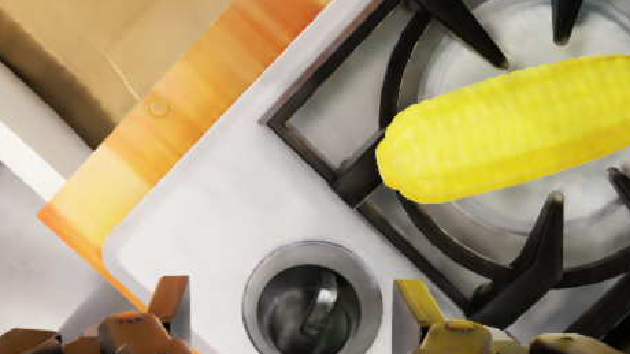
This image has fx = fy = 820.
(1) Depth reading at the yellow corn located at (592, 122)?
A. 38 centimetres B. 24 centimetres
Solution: B. 24 centimetres
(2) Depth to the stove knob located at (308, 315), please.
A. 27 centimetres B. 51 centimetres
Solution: A. 27 centimetres
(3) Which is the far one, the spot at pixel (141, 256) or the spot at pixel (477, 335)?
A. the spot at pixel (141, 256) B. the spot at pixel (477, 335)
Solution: A. the spot at pixel (141, 256)
